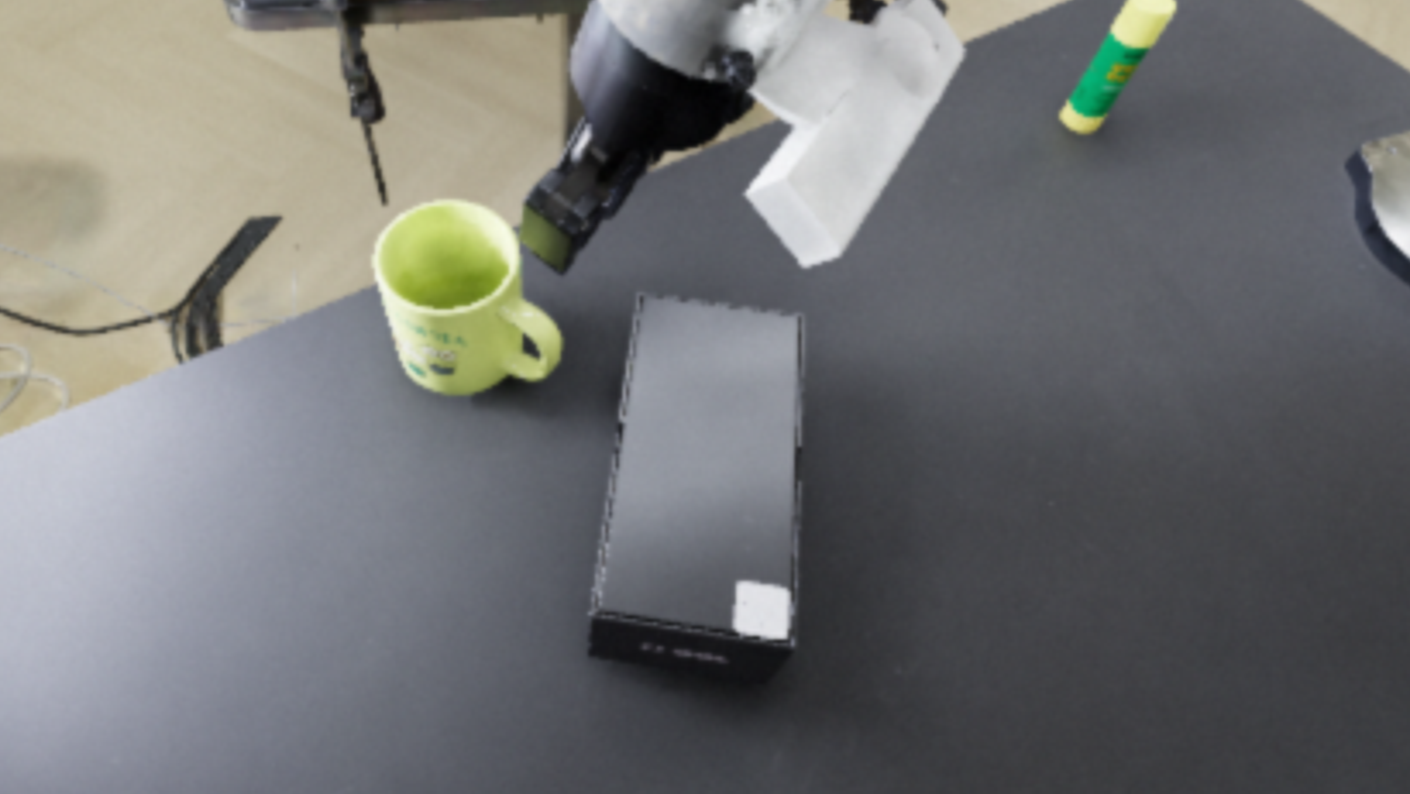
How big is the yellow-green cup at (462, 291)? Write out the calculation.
Real size ≈ 12.1 cm
Endpoints: (433, 203), (493, 384)
Apparent size = √((493 − 433)² + (384 − 203)²) = 191 px
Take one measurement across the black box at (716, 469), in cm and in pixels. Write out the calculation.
Real size ≈ 9.3 cm
Endpoints: (619, 456), (793, 480)
Apparent size = √((793 − 619)² + (480 − 456)²) = 176 px
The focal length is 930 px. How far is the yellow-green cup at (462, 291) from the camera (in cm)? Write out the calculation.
Distance from the camera = focal length × real size ÷ apparent size = 930 × 12.1 ÷ 191 = 58.9 cm
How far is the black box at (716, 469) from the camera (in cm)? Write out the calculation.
Distance from the camera = focal length × real size ÷ apparent size = 930 × 9.3 ÷ 176 = 49.1 cm
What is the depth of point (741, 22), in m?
0.311
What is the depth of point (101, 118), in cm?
177.2
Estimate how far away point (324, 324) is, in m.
0.636
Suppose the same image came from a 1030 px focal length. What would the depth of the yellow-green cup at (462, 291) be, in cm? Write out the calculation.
Distance from the camera = focal length × real size ÷ apparent size = 1030 × 12.1 ÷ 191 = 65.3 cm
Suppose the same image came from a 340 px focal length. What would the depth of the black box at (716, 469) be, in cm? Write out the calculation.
Distance from the camera = focal length × real size ÷ apparent size = 340 × 9.3 ÷ 176 = 18.0 cm
